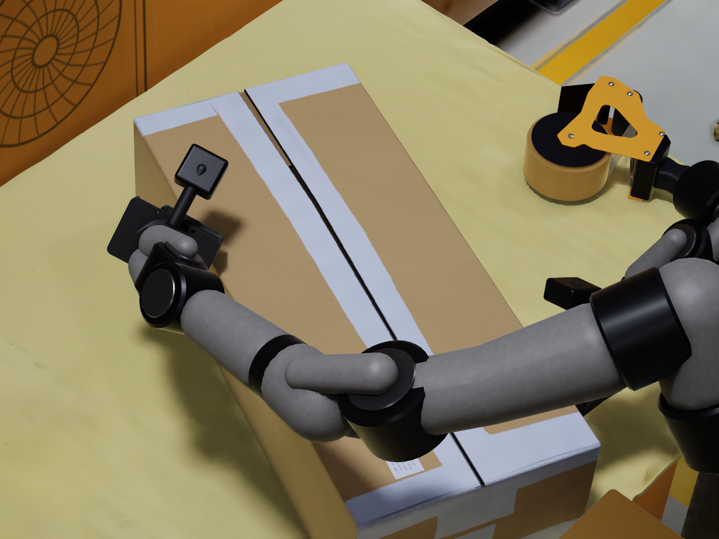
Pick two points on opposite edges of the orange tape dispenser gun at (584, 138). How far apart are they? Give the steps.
Physical span ≈ 16.7 cm
Edge pixels: (526, 138), (669, 138)
Span in pixels = 669 - 526 = 143 px
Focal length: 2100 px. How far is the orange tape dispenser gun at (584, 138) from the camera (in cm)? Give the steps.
Distance from the camera = focal length * physical span / span in pixels = 2100 * 16.7 / 143 = 245.2 cm
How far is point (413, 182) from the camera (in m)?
2.259
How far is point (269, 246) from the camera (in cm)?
218.2
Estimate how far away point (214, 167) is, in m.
2.100
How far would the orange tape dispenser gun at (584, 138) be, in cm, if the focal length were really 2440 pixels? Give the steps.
Distance from the camera = focal length * physical span / span in pixels = 2440 * 16.7 / 143 = 285.0 cm
